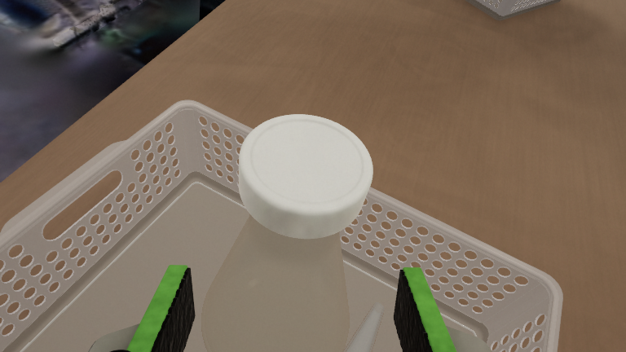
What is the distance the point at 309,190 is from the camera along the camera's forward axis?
15.7 centimetres

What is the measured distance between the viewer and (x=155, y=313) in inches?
4.81

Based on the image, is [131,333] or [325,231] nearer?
[131,333]

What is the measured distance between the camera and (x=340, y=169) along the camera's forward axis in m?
0.166

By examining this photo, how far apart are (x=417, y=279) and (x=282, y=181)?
0.060m

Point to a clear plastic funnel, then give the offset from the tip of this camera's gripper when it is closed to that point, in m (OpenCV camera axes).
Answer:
[367,338], offset (0.042, 0.067, 0.113)

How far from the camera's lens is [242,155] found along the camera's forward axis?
0.163 meters

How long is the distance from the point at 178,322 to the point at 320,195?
6.5 centimetres

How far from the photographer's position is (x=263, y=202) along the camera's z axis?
0.153 meters

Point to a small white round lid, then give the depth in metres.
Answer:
(330, 189), 0.159 metres

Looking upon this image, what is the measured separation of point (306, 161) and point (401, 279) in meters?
0.058

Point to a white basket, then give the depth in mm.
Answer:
[194,218], 339 mm

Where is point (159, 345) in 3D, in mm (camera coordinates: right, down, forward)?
(-42, 46, 113)

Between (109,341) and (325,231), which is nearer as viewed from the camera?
(109,341)

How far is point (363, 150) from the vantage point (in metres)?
0.174

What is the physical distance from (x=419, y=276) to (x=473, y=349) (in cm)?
3.0

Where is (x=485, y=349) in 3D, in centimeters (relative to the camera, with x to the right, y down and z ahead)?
(4.8, 4.9, 11.7)

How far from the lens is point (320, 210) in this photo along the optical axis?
151 millimetres

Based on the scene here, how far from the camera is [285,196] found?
0.153 meters

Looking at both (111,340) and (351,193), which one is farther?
(351,193)
